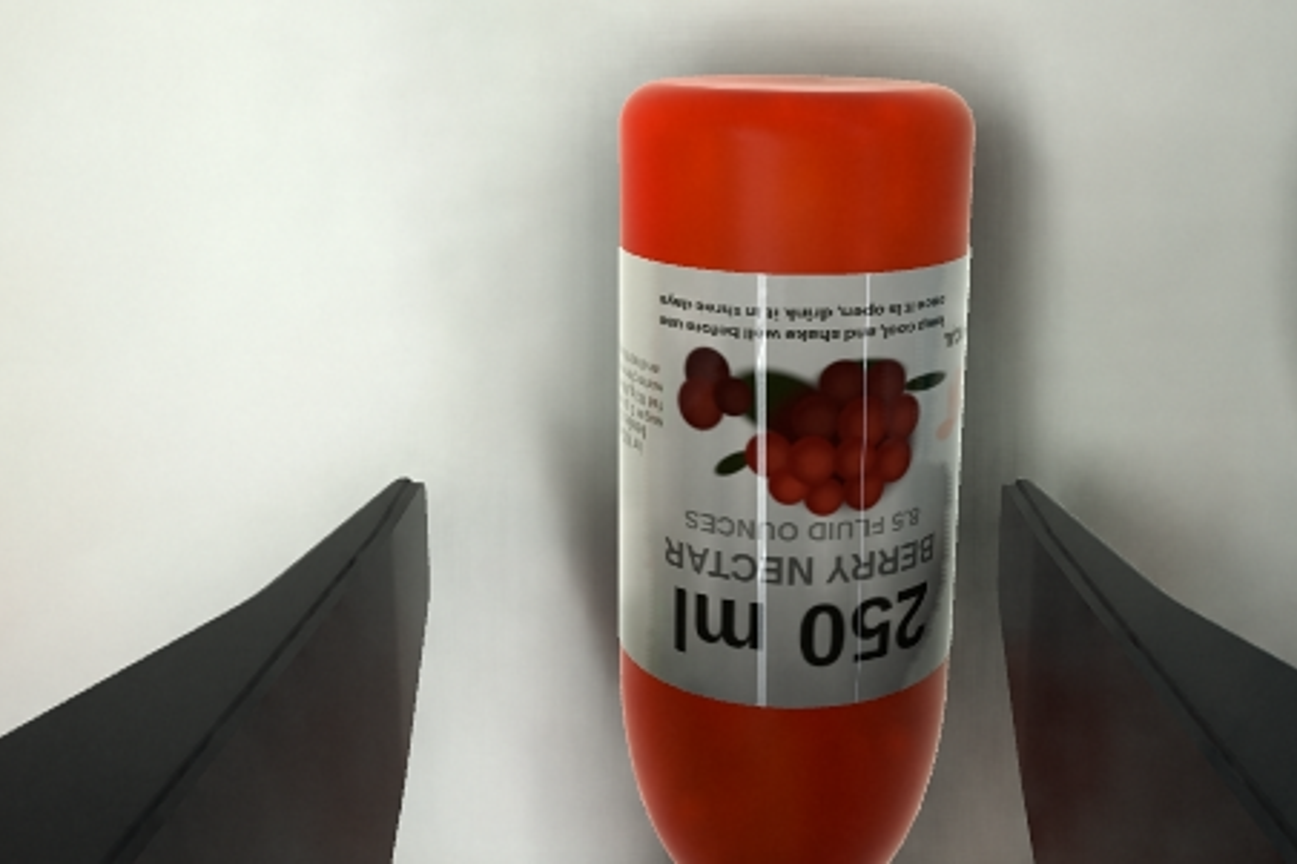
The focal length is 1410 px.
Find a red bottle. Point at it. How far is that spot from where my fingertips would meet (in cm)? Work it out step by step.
Where the fingertips would meet: at (712, 540), depth ≈ 13.3 cm
Red bottle: at (845, 276), depth ≈ 11.5 cm
Ahead = object depth - fingertip depth = 11.5 - 13.3 = -1.8 cm
Right of the fingertips ≈ 1.1 cm
Down from the fingertips ≈ -2.5 cm
Straight-line distance = √(ahead² + right² + down²) = √((-1.8)² + 1.1² + (-2.5)²) = 3.3 cm
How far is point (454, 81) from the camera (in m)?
0.15
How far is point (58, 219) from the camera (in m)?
0.16
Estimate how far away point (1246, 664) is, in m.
0.09
